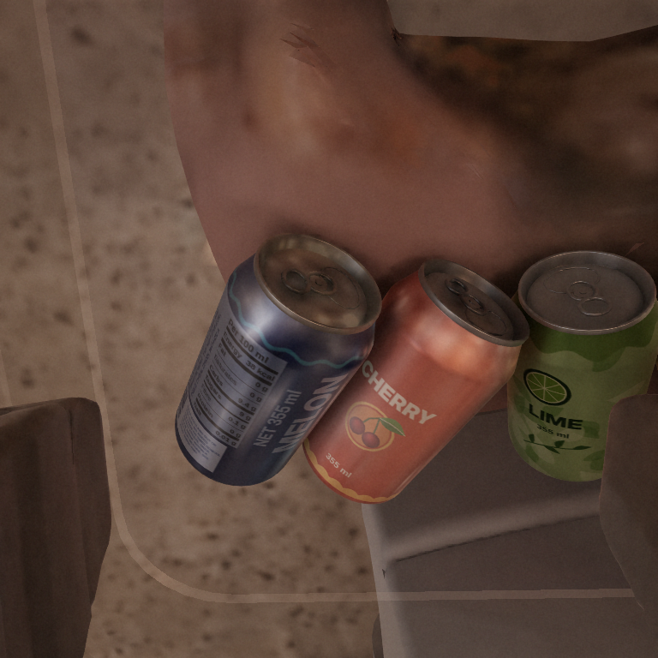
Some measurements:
Input: How far away from the viewer does the spot at (x=580, y=326) sit?
Output: ~20cm
Input: Which one is less deep in the scene, the blue can at (x=305, y=302) or the spot at (x=657, y=515)?
Output: the spot at (x=657, y=515)
Input: Where along the depth axis is the spot at (x=313, y=371), counting from the camera?
Output: ~18cm
Input: does the camera sit more than 16cm from the spot at (x=546, y=383)
Output: yes
Input: Measure the spot at (x=546, y=383) to the spot at (x=485, y=297), straight line.
Output: ~5cm
Input: So how far away from us is the spot at (x=309, y=336) in this picture?
Output: ~17cm
Input: what is distance of the spot at (x=502, y=184) to the camera
Output: ~23cm
